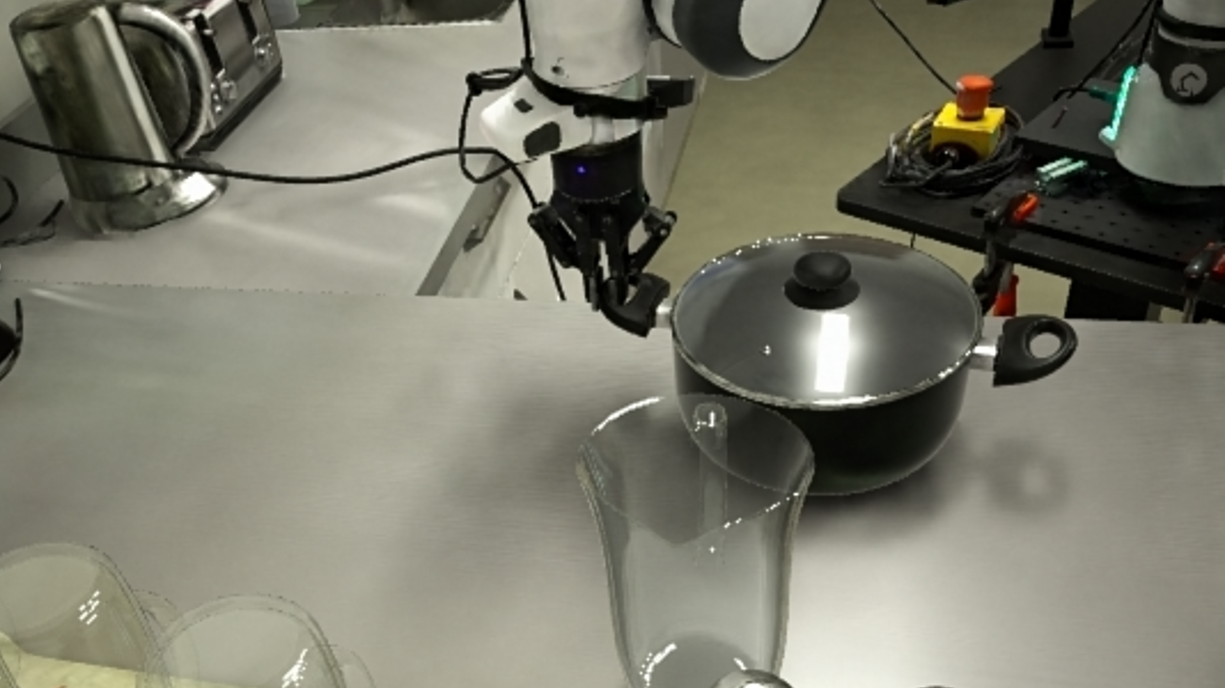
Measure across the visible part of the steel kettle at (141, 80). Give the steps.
Real span ≈ 21.9 cm
Endpoints: (23, 65), (210, 89)
Apparent span = √((210 - 23)² + (89 - 65)²) = 189 px
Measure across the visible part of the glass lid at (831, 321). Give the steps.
Real span ≈ 24.6 cm
Endpoints: (669, 321), (984, 321)
Apparent span = 984 - 669 = 315 px
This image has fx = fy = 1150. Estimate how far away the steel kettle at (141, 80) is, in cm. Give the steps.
Depth = focal length · real span / apparent span = 1150 · 21.9 / 189 = 133.3 cm
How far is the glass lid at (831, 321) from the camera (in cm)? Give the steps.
Depth = focal length · real span / apparent span = 1150 · 24.6 / 315 = 89.8 cm
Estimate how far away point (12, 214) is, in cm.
156.8
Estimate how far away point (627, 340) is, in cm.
114.8
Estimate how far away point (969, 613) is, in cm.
83.3
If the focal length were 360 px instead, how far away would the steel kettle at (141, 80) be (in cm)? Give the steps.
Depth = focal length · real span / apparent span = 360 · 21.9 / 189 = 41.7 cm
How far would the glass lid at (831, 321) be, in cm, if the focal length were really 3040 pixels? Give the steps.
Depth = focal length · real span / apparent span = 3040 · 24.6 / 315 = 237.4 cm
